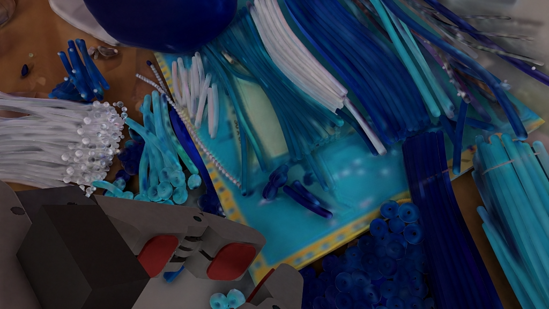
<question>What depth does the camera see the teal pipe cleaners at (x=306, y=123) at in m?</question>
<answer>0.343 m.</answer>
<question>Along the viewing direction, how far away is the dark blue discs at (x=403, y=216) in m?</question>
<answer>0.283 m.</answer>
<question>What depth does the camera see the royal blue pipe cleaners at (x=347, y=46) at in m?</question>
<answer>0.376 m.</answer>
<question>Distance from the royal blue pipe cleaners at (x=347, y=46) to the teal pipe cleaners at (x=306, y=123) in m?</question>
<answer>0.095 m.</answer>
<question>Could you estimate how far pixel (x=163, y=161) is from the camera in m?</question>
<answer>0.370 m.</answer>
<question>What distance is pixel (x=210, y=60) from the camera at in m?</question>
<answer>0.433 m.</answer>
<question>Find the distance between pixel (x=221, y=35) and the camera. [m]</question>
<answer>0.438 m.</answer>
